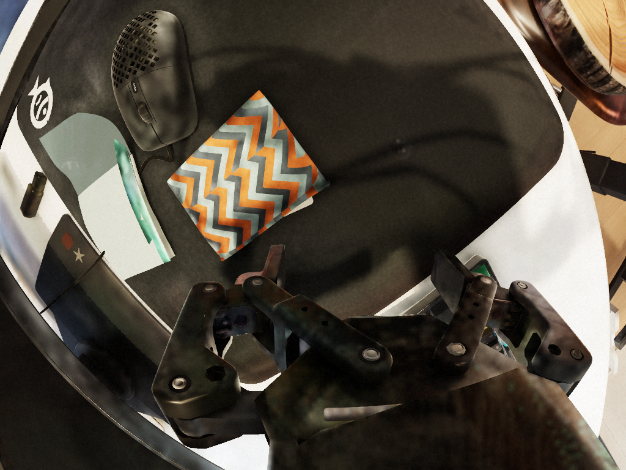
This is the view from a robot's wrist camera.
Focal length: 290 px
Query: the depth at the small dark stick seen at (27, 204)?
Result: Estimated at 8.4 in.
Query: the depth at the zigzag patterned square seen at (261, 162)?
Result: Estimated at 7.4 in.
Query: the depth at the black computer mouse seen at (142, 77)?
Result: Estimated at 6.0 in.
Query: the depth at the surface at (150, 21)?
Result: Estimated at 5.7 in.
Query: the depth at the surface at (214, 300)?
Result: Estimated at 3.9 in.
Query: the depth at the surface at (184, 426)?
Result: Estimated at 2.4 in.
